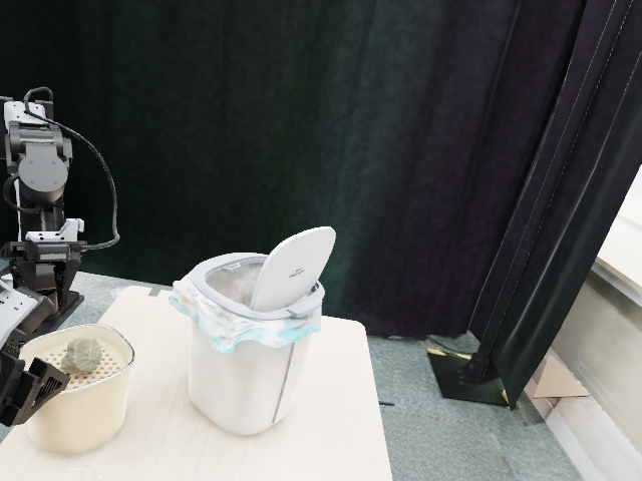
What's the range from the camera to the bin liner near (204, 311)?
2.2 ft

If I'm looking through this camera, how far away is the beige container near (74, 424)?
2.1 ft

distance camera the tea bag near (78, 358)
2.1 ft

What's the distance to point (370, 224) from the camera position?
6.6 ft

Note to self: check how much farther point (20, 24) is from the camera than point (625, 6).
1.2 ft

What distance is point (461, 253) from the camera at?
7.2 ft

